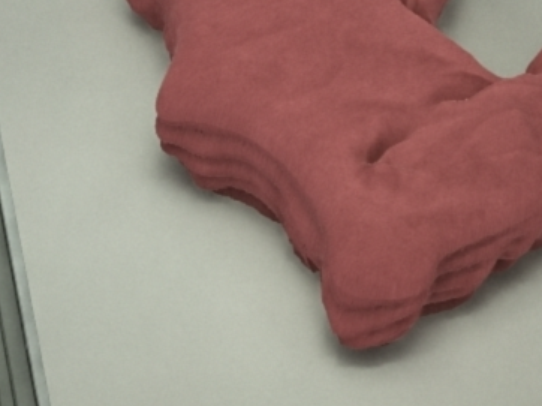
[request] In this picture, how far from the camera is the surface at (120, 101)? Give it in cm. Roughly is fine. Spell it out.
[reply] one hundred sixty-five centimetres
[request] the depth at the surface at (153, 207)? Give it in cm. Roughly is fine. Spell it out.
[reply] one hundred fifty-nine centimetres
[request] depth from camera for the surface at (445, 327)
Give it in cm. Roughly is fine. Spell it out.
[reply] one hundred fifty-two centimetres
